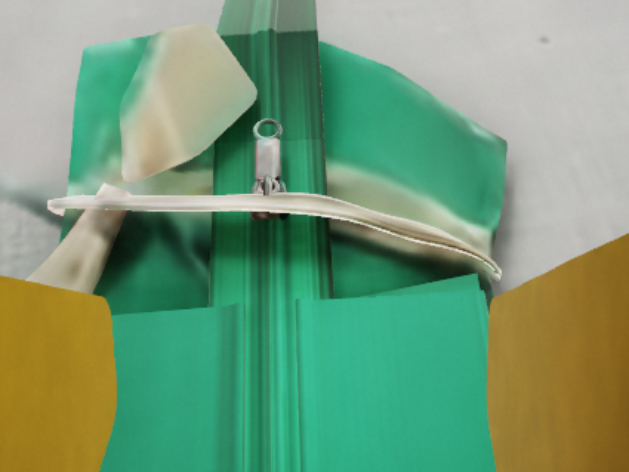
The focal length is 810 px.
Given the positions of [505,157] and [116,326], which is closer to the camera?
[116,326]

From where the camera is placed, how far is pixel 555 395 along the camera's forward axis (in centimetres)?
5.8

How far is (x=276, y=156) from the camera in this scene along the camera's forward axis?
0.176 meters

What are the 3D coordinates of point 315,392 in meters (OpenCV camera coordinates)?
(0.000, 0.029, 0.149)

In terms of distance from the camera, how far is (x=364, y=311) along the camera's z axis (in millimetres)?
158

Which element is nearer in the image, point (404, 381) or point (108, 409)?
point (108, 409)

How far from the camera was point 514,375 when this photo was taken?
7.7cm

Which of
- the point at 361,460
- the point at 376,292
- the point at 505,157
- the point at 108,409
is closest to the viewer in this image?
the point at 108,409

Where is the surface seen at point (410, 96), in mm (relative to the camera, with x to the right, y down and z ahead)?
(25, -36, 205)

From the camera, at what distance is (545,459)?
0.062m

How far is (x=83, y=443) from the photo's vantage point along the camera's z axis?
0.278ft

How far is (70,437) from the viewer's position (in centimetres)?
8.1

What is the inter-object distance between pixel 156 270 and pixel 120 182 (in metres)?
0.025

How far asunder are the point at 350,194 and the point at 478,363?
4.9cm

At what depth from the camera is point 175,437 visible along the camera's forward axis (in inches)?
5.79

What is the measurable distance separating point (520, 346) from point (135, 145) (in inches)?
4.90

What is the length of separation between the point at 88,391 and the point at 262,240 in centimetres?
8.4

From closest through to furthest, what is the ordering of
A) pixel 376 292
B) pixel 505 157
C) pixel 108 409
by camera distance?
pixel 108 409, pixel 376 292, pixel 505 157

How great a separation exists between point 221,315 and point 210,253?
1.5cm

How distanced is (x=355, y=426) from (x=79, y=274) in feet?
0.218

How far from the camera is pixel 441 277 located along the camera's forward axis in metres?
0.178

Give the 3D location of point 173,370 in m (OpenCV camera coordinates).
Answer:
(-0.026, 0.025, 0.154)
